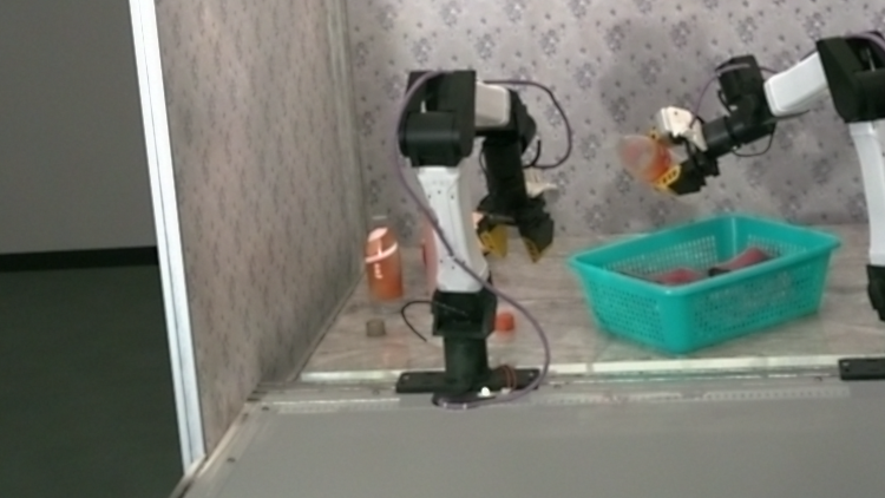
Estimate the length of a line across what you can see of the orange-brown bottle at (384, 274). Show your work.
Physical span ≈ 15.8 cm
Edge pixels: (379, 216), (388, 313)
Span in the image = √((388 − 379)² + (313 − 216)²) = 97 px
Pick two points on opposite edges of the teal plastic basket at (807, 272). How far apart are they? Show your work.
Physical span ≈ 38.0 cm
Edge pixels: (593, 315), (841, 246)
Span in the image = √((841 − 593)² + (315 − 246)²) = 257 px
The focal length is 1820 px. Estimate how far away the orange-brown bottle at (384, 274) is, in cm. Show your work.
Distance = focal length × physical span ÷ span in the image = 1820 × 15.8 ÷ 97 = 296.5 cm
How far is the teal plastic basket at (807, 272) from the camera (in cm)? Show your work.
Distance = focal length × physical span ÷ span in the image = 1820 × 38.0 ÷ 257 = 269.1 cm
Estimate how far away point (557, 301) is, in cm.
291.2
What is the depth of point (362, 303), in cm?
299.5
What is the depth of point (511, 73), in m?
3.27
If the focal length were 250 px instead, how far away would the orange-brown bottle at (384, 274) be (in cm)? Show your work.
Distance = focal length × physical span ÷ span in the image = 250 × 15.8 ÷ 97 = 40.7 cm
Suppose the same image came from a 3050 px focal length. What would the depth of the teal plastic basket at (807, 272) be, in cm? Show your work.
Distance = focal length × physical span ÷ span in the image = 3050 × 38.0 ÷ 257 = 451.0 cm
